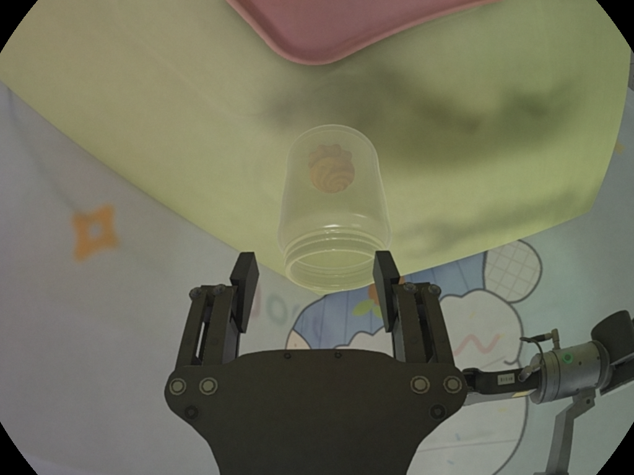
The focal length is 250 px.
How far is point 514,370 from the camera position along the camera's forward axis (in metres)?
0.173

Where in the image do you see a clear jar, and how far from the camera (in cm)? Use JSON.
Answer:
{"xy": [321, 185], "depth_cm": 16.2}

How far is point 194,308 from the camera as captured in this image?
8.6 centimetres

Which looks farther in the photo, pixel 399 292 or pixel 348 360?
pixel 399 292

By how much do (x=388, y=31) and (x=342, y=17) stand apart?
32mm

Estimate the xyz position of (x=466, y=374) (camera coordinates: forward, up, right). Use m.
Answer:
(0.183, -0.128, 0.140)

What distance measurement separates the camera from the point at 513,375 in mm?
171

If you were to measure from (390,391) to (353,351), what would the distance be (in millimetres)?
17

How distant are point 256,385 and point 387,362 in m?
0.038

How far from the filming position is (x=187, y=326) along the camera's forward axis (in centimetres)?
7.9

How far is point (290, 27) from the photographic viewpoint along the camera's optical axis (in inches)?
5.12

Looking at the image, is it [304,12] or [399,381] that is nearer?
[399,381]

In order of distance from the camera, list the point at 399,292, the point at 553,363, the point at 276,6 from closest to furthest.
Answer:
1. the point at 399,292
2. the point at 276,6
3. the point at 553,363

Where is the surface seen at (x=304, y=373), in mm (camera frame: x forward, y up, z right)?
(64, -39, -4)

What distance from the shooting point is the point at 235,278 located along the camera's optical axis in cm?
10.4

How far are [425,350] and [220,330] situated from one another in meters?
0.077

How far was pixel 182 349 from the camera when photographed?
71mm

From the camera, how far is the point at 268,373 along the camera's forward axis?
2.53 inches
